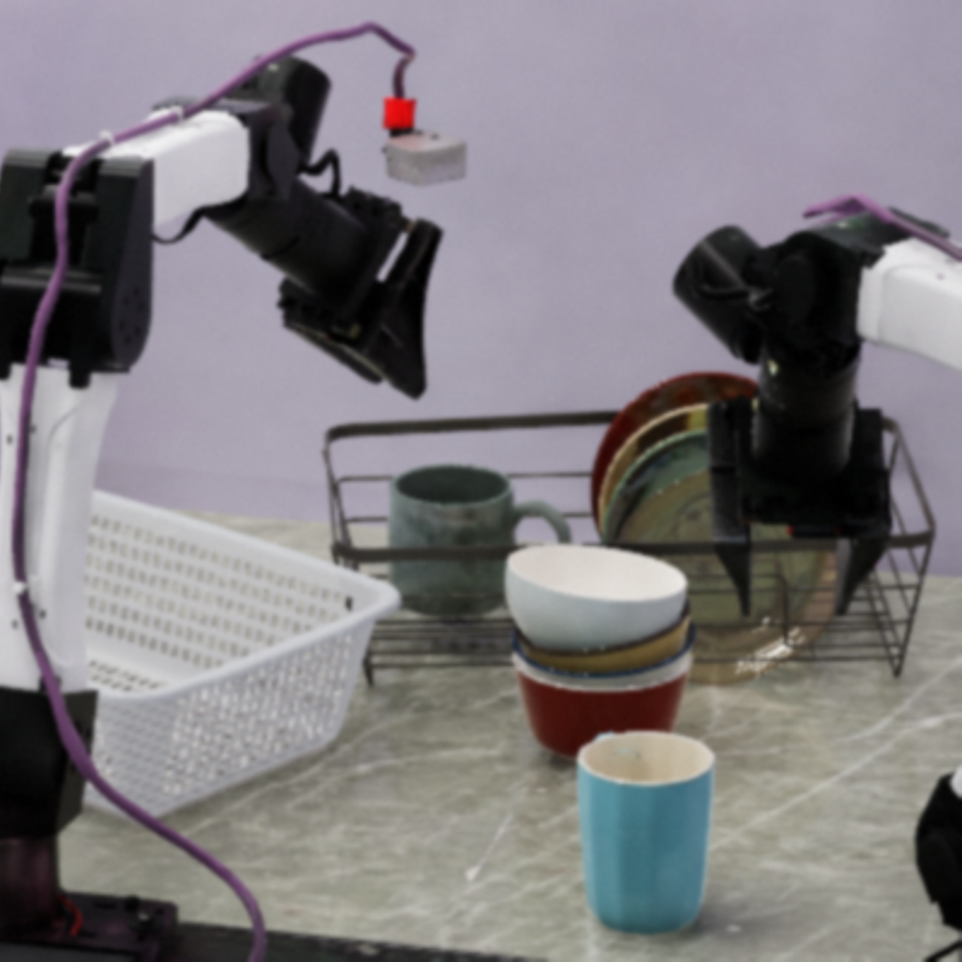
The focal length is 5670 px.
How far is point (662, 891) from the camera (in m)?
3.433
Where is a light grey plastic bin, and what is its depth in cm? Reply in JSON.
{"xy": [150, 729], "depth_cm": 357.7}
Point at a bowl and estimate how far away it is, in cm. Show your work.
Location: (563, 604)
Edges: (508, 597), (685, 597)
Size in the image = 685 - 508 = 177 px
Physical size: about 11.4 cm
Depth = focal length * physical size / size in the image = 5670 * 11.4 / 177 = 365.2 cm
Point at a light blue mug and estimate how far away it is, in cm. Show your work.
Location: (655, 809)
Edges: (645, 731), (645, 935)
Size in the image = 935 - 731 = 204 px
Physical size: about 12.8 cm
Depth = focal length * physical size / size in the image = 5670 * 12.8 / 204 = 355.8 cm
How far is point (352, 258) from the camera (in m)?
3.713
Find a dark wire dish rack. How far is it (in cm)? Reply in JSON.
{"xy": [345, 551], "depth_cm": 377.1}
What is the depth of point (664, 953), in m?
3.424
